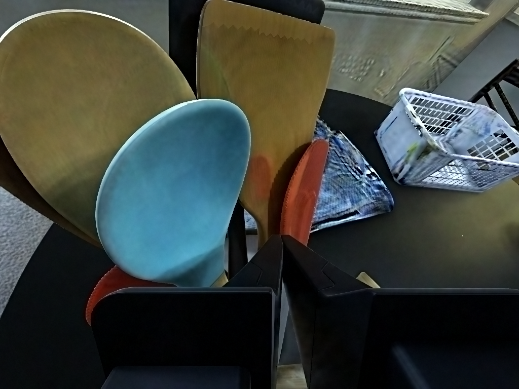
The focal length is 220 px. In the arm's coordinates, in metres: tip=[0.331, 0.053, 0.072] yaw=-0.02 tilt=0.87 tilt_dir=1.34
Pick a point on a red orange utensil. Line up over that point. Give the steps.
Red orange utensil: pixel (302, 195)
Going straight down, the gripper lands at: (249, 278)
Offset right in the picture ≈ 0.019 m
Offset up in the picture ≈ 0.035 m
Picture right, in the arm's axes = (cos(yaw), sin(yaw)) = (cos(-0.02), sin(-0.02)) = (1.000, -0.020)
Picture up, in the arm's axes = (-sin(yaw), cos(yaw)) = (0.020, 1.000)
Move = offset right × picture right + offset up × picture up = 0.019 × (1.000, -0.020) + 0.035 × (0.020, 1.000) = (0.020, 0.035) m
Target = tip + move = (0.331, 0.053) + (0.020, 0.035) = (0.351, 0.088) m
Distance to move = √(0.020² + 0.035²) = 0.040 m
Already lined up (within 0.02 m)? 0.040 ≥ 0.02, so no
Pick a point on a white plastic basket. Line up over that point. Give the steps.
White plastic basket: pixel (427, 168)
Going straight down, the gripper lands at: (249, 278)
Offset right in the picture ≈ 0.356 m
Offset up in the picture ≈ 0.229 m
Picture right, in the arm's axes = (cos(yaw), sin(yaw)) = (cos(-0.02), sin(-0.02)) = (1.000, -0.020)
Picture up, in the arm's axes = (-sin(yaw), cos(yaw)) = (0.020, 1.000)
Move = offset right × picture right + offset up × picture up = 0.356 × (1.000, -0.020) + 0.229 × (0.020, 1.000) = (0.361, 0.222) m
Target = tip + move = (0.331, 0.053) + (0.361, 0.222) = (0.692, 0.275) m
Distance to move = √(0.361² + 0.222²) = 0.424 m
Already lined up (within 0.02 m)? 0.424 ≥ 0.02, so no
